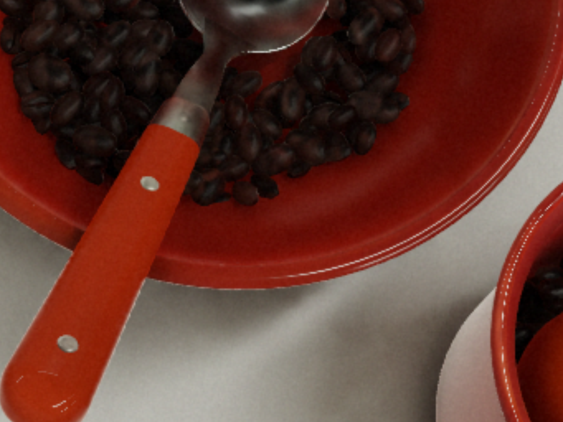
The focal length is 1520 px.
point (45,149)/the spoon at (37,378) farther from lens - point (45,149)
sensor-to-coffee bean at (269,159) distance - 38 centimetres
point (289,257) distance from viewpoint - 34 centimetres
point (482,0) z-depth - 38 centimetres
